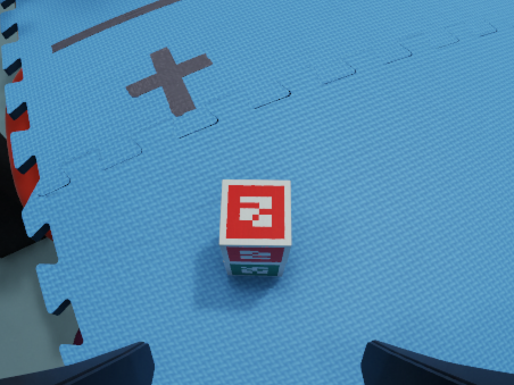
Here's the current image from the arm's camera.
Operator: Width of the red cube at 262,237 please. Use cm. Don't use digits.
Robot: three centimetres
